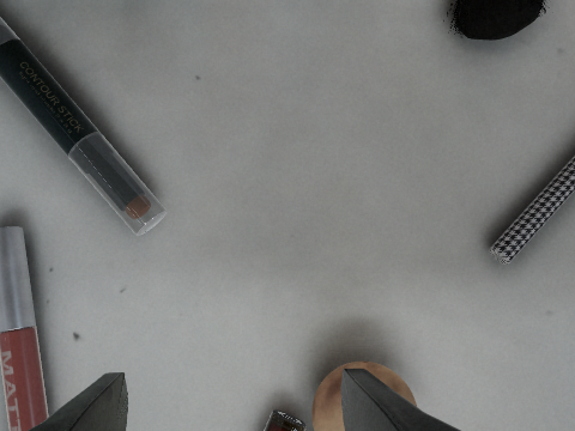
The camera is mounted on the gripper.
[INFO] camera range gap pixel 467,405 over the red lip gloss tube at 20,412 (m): 0.032
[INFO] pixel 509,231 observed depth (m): 0.250
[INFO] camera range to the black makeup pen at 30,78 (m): 0.229
